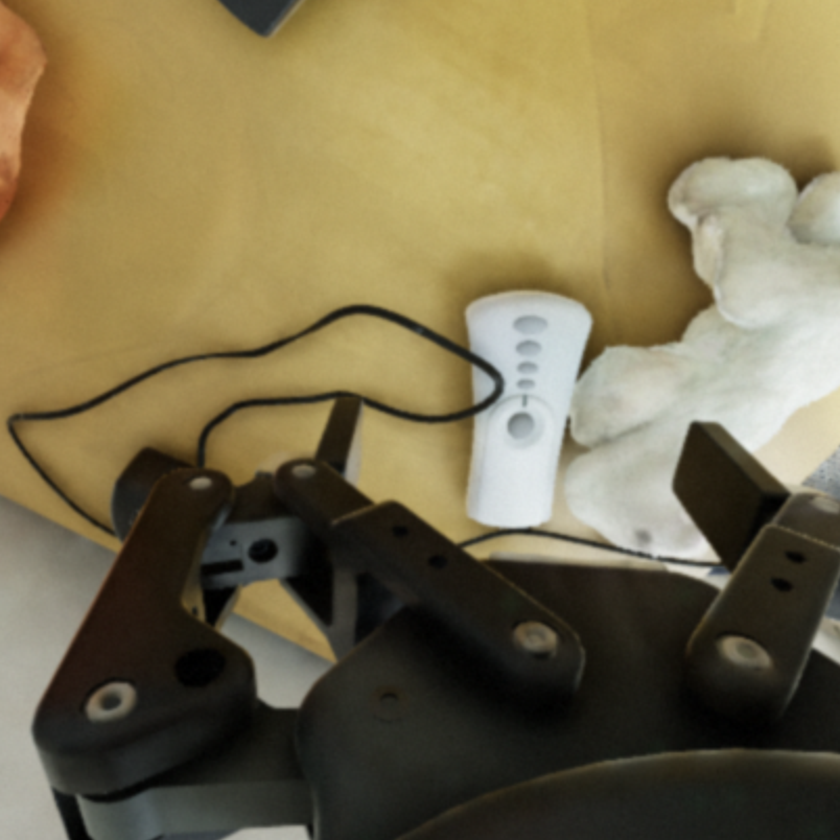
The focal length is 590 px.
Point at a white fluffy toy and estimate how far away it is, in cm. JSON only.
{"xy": [828, 304], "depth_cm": 22.3}
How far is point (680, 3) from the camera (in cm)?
25.7
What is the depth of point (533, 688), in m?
0.07
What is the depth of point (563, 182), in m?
0.29
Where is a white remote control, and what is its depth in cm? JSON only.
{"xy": [515, 337], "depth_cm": 29.0}
